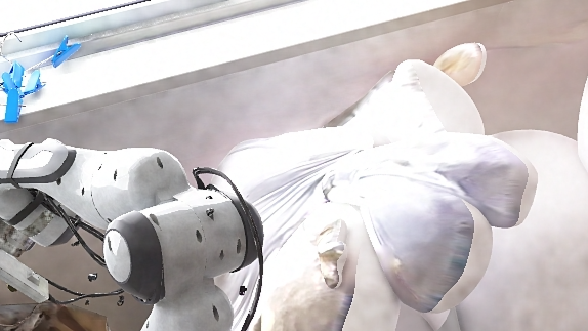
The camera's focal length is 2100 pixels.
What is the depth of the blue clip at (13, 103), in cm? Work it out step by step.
True span ~ 5.3 cm
Endpoints: (4, 121), (19, 93)
Span in pixels = sqrt((19 - 4)**2 + (121 - 93)**2) = 32 px
Distance from the camera = focal length * true span / span in pixels = 2100 * 5.3 / 32 = 347.8 cm
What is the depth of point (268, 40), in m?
3.55
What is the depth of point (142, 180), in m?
2.74
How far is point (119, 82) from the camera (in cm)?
344.4
